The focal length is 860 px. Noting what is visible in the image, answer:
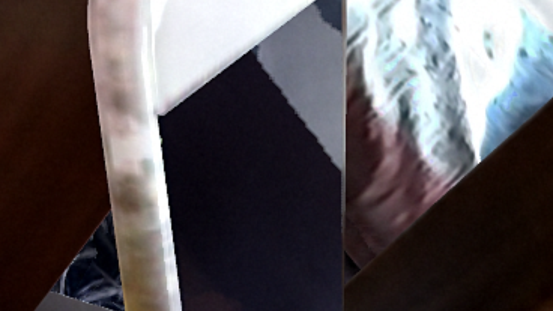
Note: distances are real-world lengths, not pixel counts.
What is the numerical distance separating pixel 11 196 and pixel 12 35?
0.100ft

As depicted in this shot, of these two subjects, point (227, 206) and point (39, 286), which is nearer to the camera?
point (227, 206)

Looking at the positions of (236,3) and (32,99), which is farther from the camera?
(32,99)

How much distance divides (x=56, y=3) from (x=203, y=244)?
0.043 m

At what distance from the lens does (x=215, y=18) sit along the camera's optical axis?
9.1 centimetres

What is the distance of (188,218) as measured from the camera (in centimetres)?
9.0

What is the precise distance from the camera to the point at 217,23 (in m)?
0.092

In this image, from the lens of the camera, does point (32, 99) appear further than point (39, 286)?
No

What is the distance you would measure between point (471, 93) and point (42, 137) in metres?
0.580

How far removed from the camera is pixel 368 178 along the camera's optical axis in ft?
2.083

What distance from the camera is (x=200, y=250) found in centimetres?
9.4

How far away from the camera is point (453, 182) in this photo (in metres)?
0.626

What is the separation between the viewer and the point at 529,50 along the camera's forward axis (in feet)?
2.528

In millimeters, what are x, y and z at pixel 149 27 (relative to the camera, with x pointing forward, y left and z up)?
(79, 11, 11)

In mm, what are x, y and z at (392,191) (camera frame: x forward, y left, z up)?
(634, -87, -27)

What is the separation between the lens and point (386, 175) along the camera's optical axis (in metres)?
0.630
